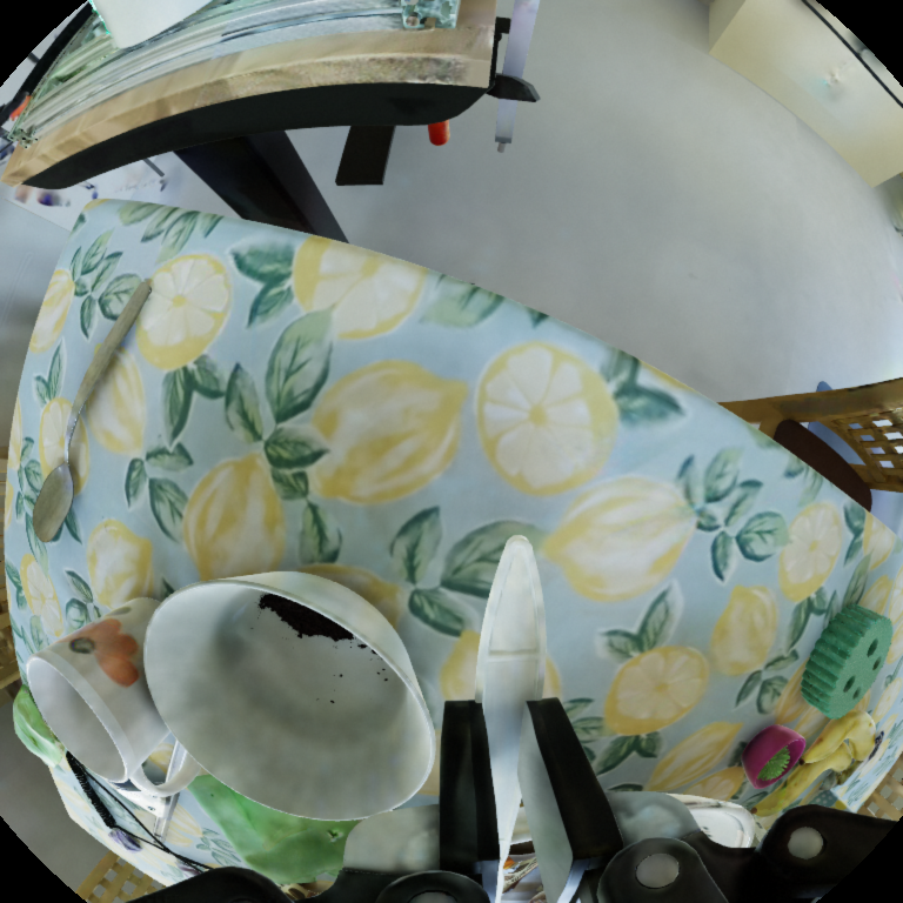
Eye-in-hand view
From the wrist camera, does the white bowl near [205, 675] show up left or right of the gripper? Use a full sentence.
With respect to the fingers, the white bowl near [205, 675] is located on the left.
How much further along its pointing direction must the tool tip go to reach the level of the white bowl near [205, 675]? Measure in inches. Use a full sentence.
The axial distance from the jaws to the white bowl near [205, 675] is 4.1 inches.
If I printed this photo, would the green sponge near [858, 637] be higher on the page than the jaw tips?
Yes.
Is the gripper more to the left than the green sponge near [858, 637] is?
yes
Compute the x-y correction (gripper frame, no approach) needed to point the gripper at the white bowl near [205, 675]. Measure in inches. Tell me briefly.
It's 5.9 inches to the left and 3.0 inches down.
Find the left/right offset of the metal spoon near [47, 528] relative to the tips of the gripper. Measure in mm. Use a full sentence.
To line the gripper up with the metal spoon near [47, 528], it needs to move 308 millimetres to the left.
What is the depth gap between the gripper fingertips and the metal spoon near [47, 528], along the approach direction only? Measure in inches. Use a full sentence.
The metal spoon near [47, 528] lies ahead of the gripper tips, along the gripper axis, by 4.7 inches.
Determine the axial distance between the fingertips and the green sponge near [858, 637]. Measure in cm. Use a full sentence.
In the gripper's forward direction, the gap from the tips to the green sponge near [858, 637] measures 9.8 centimetres.
